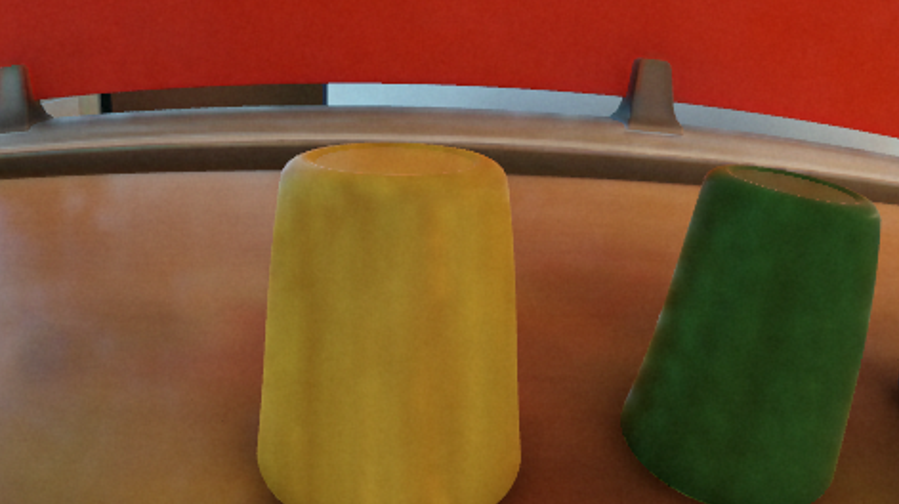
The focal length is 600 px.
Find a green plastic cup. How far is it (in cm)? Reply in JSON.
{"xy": [739, 335], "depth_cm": 13.1}
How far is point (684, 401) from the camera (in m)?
0.146
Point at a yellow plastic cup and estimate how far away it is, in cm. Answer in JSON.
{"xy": [394, 457], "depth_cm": 13.0}
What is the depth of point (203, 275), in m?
0.294
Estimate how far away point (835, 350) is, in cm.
12.1
